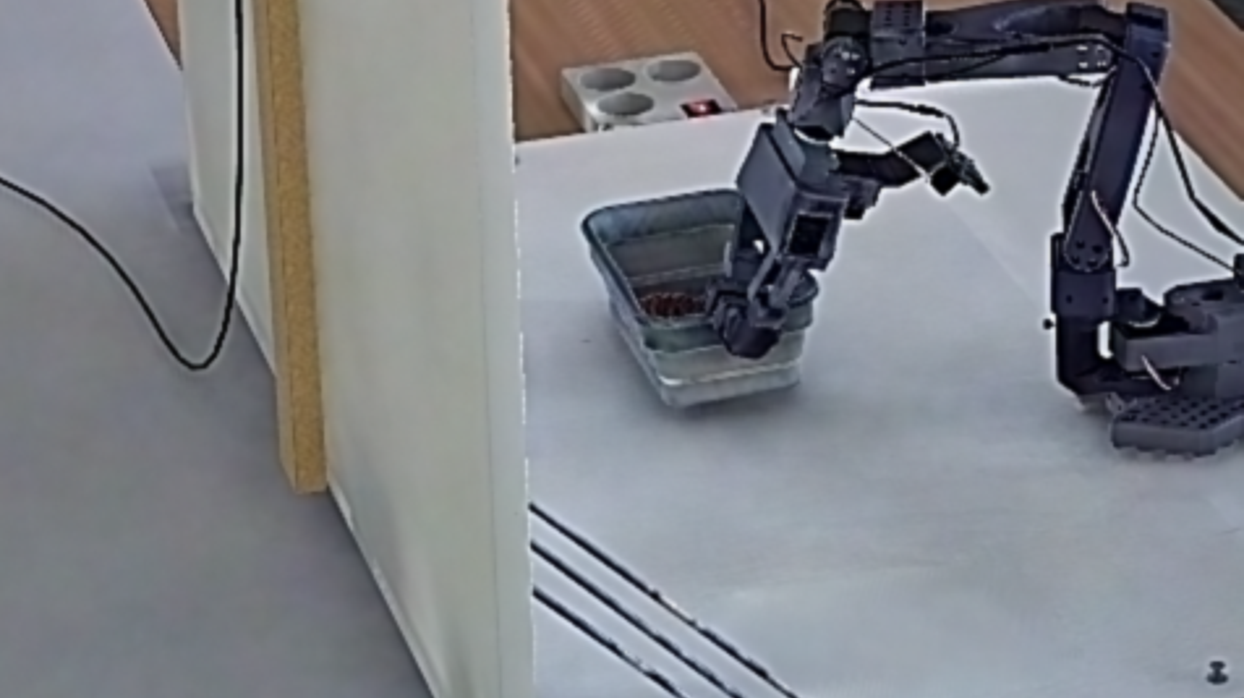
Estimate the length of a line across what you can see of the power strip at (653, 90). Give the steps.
True size ≈ 10.1 cm
Edge pixels: (567, 102), (718, 81)
Size in pixels = sqrt((718 - 567)^2 + (102 - 81)^2) = 152 px
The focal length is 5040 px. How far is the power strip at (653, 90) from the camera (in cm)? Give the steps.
Distance = focal length * true size / size in pixels = 5040 * 10.1 / 152 = 334.9 cm
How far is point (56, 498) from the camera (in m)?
2.880
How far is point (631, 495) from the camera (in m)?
2.813
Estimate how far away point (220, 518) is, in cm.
284.8
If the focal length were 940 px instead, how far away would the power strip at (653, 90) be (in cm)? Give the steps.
Distance = focal length * true size / size in pixels = 940 * 10.1 / 152 = 62.5 cm
